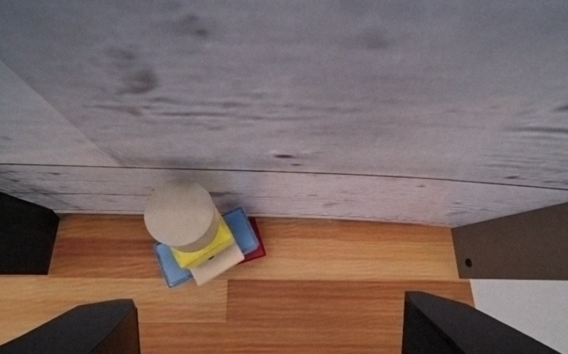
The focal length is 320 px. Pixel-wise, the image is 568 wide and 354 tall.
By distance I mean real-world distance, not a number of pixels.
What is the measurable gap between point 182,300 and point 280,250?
8.3cm

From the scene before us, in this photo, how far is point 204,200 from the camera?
5.08 inches

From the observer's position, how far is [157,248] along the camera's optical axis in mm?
189

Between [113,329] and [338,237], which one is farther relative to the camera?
[338,237]

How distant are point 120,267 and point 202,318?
0.242 ft

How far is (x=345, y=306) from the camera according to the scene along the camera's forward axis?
0.250 m

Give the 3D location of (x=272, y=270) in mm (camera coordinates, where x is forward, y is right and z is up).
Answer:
(251, -9, -76)

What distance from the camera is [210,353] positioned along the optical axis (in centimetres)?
22.8

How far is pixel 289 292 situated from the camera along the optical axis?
0.812 ft

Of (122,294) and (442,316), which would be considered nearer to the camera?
(442,316)

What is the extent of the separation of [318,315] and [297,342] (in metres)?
0.025

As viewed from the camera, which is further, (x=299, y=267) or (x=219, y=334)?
(x=299, y=267)

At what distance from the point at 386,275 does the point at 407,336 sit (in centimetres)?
21.4

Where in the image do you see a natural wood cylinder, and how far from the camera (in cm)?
[184,212], 12.6 cm

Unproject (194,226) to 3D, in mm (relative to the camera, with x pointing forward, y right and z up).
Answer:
(125, -36, -21)

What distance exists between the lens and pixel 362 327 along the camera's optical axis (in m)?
0.247

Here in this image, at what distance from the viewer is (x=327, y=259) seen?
25.9 cm

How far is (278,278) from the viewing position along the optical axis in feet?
0.819
